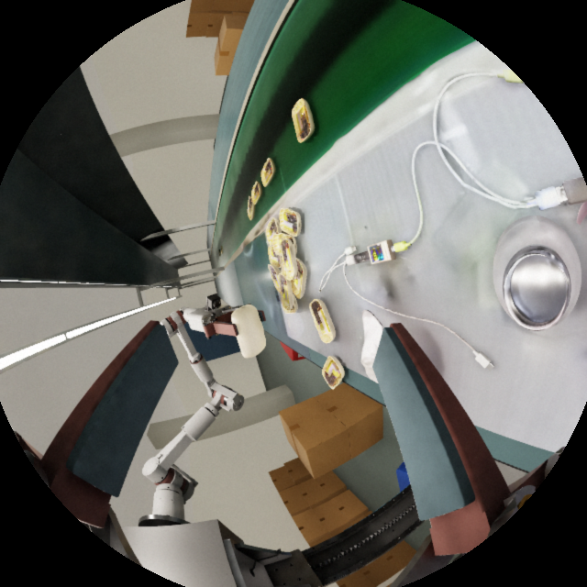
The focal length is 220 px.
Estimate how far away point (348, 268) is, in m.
0.356
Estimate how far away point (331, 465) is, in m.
1.317
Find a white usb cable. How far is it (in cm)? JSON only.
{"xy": [402, 247], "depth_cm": 23.2}
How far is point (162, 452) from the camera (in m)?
0.464
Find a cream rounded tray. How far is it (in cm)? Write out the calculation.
Location: (290, 262)
Edge pixels: (285, 238), (292, 279)
Apparent size = √((292 − 285)² + (279 − 238)²) = 42 px
Physical size ≈ 9.9 cm
Depth = focal length × physical size / apparent size = 220 × 9.9 / 42 = 51.9 cm
